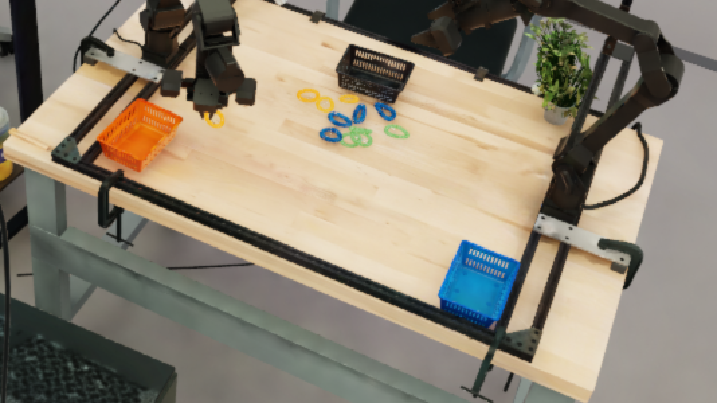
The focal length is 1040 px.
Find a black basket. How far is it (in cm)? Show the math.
Position in the image: (390, 93)
Opposite edges: (338, 63), (406, 84)
Size in pixels = sqrt((406 - 338)^2 + (84 - 63)^2) = 71 px
Physical size ≈ 16.4 cm
Depth = focal length * physical size / size in pixels = 1040 * 16.4 / 71 = 240.2 cm
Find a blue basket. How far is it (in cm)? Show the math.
Position in the image: (474, 300)
Opposite edges: (447, 271), (507, 296)
Size in pixels = sqrt((507 - 447)^2 + (296 - 271)^2) = 65 px
Physical size ≈ 11.4 cm
Depth = focal length * physical size / size in pixels = 1040 * 11.4 / 65 = 182.4 cm
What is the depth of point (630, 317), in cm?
300.0
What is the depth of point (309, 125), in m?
2.241
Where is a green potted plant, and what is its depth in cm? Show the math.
Position in the image: (557, 61)
Opposite edges: (537, 75), (589, 63)
Size in pixels = sqrt((589 - 537)^2 + (75 - 63)^2) = 53 px
Physical size ≈ 11.0 cm
Depth = focal length * physical size / size in pixels = 1040 * 11.0 / 53 = 215.8 cm
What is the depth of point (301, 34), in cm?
248.0
